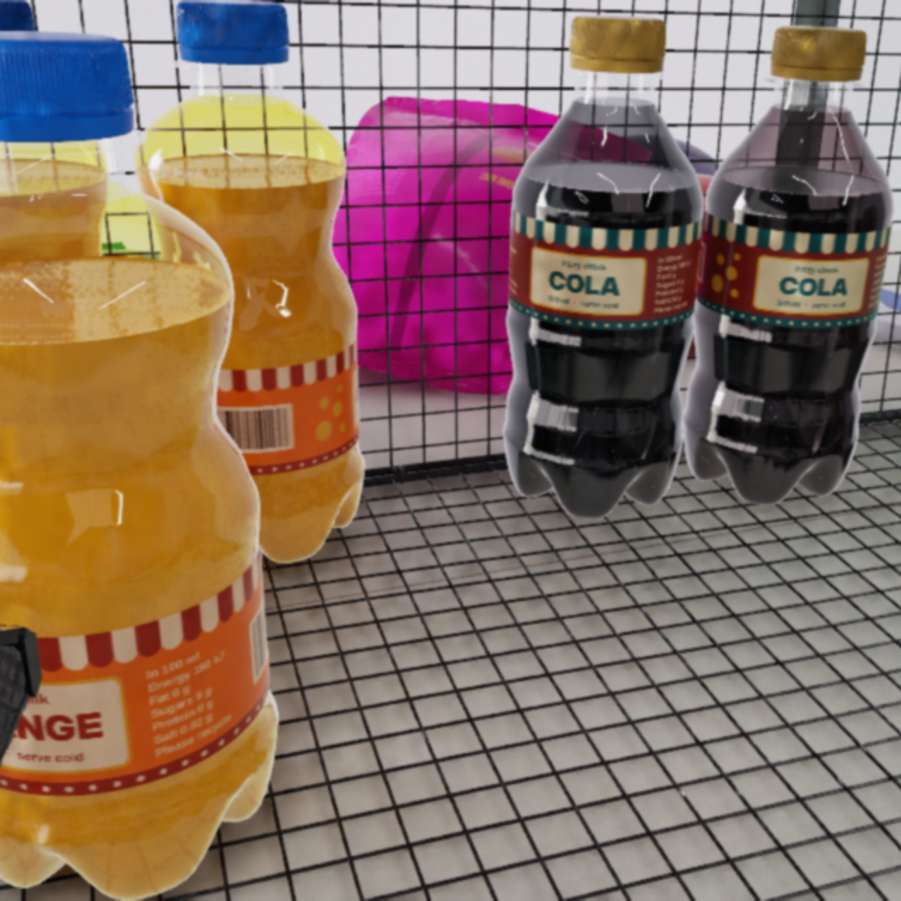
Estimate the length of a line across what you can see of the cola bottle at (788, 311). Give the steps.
Real size ≈ 13.9 cm
Opposite edges: (768, 505), (812, 80)
Size in pixels = √((812 − 768)² + (505 − 80)²) = 427 px
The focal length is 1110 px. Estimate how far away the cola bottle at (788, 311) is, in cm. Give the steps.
Depth = focal length × real size ÷ size in pixels = 1110 × 13.9 ÷ 427 = 36.1 cm
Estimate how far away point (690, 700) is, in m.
0.29
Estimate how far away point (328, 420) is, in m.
0.33
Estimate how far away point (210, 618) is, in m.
0.20
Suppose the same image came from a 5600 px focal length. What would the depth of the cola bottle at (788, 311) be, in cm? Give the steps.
Depth = focal length × real size ÷ size in pixels = 5600 × 13.9 ÷ 427 = 182.3 cm
